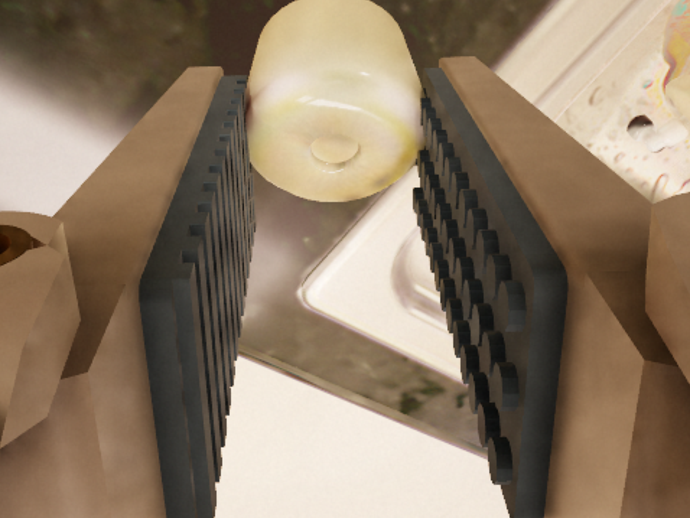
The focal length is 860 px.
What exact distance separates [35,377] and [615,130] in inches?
22.24

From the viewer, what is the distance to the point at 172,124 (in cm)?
7.7

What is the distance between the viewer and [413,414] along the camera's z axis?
41.3cm

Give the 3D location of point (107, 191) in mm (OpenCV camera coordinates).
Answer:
(-18, -5, 62)

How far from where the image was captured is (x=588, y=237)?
0.175 feet

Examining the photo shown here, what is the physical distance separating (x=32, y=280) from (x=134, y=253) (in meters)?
0.015

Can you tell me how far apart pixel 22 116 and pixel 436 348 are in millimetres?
204

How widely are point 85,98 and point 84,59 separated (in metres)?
0.013

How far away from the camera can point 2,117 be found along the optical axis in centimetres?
26.2

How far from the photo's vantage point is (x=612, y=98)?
0.544 m

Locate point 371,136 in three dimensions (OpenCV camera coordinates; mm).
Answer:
(3, -14, 94)

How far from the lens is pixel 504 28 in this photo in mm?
297

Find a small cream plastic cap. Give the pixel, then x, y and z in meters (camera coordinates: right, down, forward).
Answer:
(311, 142), at (-0.004, -0.013, 0.094)

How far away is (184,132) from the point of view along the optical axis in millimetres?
75

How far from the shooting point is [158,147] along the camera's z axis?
2.80 inches
